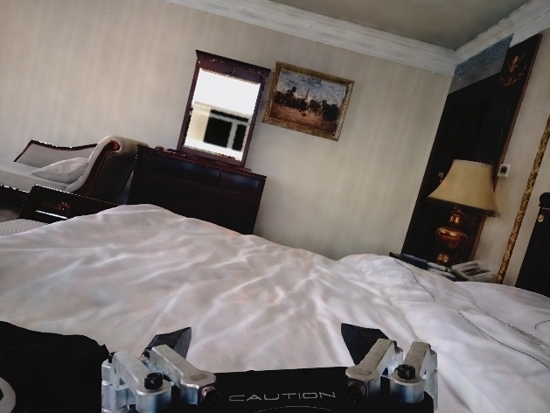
Hey, which is nearer the camera, the spot at column 391, row 316 or the spot at column 241, row 260?
the spot at column 391, row 316
need distance the spot at column 393, row 320 to the spot at column 391, row 316
Roughly is fine.
1 inch
Camera distance of the spot at column 260, row 283? Roughly is fine.
42 inches
